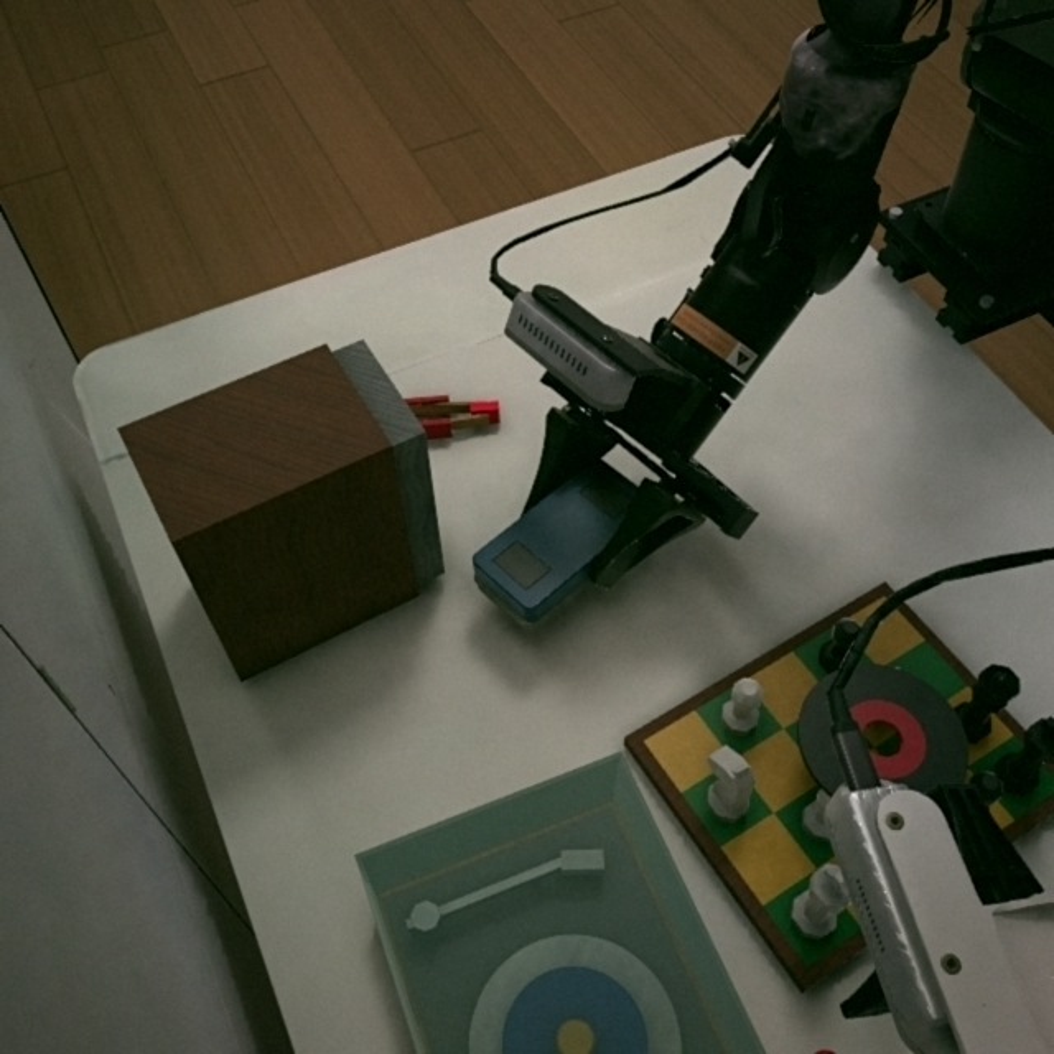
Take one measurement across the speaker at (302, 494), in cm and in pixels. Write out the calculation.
Real span ≈ 12.0 cm
Opposite edges: (177, 556), (393, 451)
Apparent span = √((393 − 177)² + (556 − 451)²) = 240 px
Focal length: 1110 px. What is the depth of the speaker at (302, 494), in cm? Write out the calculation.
Distance = focal length × real span ÷ apparent span = 1110 × 12.0 ÷ 240 = 55.5 cm
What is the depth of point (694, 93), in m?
2.227
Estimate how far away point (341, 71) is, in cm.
228.4
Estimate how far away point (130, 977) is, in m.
0.402
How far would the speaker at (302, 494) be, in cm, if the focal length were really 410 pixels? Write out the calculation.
Distance = focal length × real span ÷ apparent span = 410 × 12.0 ÷ 240 = 20.5 cm
